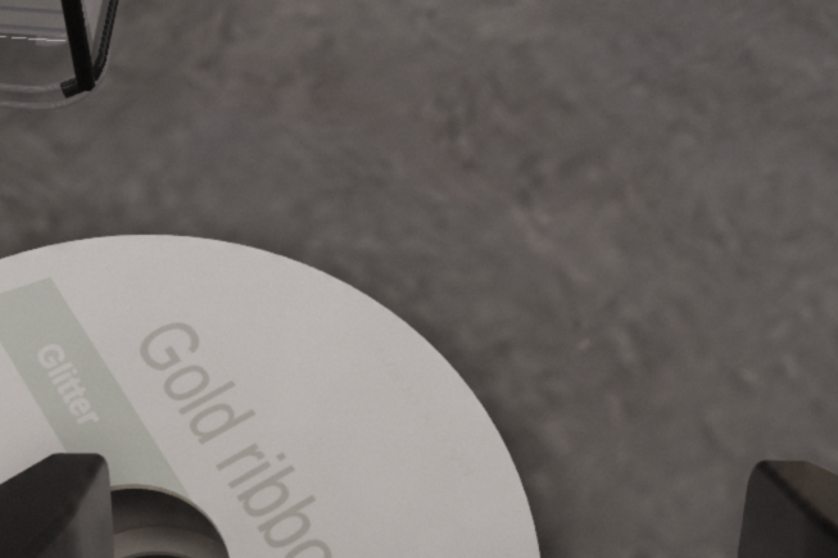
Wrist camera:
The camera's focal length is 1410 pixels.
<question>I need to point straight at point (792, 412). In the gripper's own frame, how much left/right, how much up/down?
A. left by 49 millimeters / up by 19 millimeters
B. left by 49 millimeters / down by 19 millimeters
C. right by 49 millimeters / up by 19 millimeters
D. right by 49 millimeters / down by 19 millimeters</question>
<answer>D</answer>
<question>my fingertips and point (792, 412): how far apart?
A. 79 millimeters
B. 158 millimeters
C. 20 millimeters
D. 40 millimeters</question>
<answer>A</answer>
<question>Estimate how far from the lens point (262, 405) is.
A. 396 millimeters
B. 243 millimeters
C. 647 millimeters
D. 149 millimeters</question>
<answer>D</answer>
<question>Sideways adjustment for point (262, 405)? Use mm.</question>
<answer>Left by 15 millimeters</answer>
